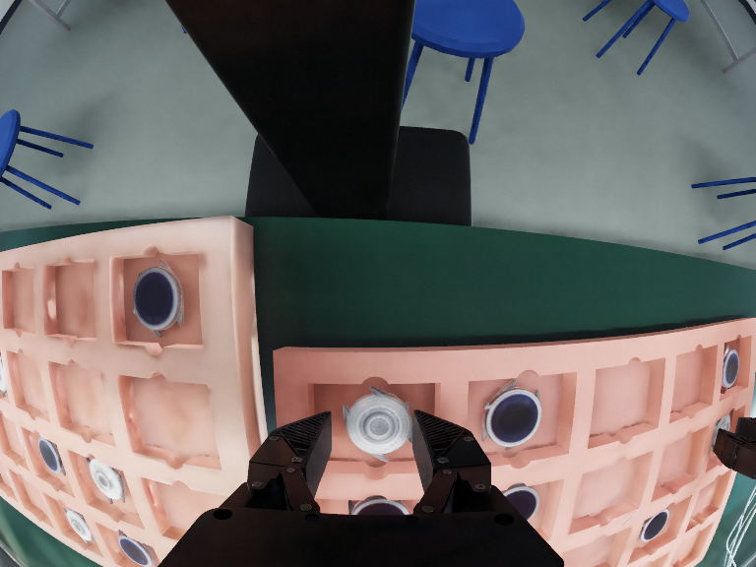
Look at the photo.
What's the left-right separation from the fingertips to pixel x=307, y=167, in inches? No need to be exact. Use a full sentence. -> The lateral offset of pixel x=307, y=167 from the gripper fingertips is 3 inches to the left.
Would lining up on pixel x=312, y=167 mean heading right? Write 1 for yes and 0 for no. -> 0
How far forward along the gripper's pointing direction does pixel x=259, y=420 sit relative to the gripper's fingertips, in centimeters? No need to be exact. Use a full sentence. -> In the gripper's forward direction, the gap from the tips to pixel x=259, y=420 measures 1 centimeter.
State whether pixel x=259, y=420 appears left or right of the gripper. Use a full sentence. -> Pixel x=259, y=420 is positioned to the gripper's left.
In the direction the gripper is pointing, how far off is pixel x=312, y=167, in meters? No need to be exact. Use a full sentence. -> Moving straight along its axis, the tool tip reaches the level of pixel x=312, y=167 after 0.19 meters.
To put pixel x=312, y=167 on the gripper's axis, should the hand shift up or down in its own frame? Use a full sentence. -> For pointing at pixel x=312, y=167, the required vertical shift in the gripper's own frame is up.
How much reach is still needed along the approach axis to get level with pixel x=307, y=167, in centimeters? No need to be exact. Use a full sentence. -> For the fingertips to be even with pixel x=307, y=167, the arm must advance 19 centimeters.
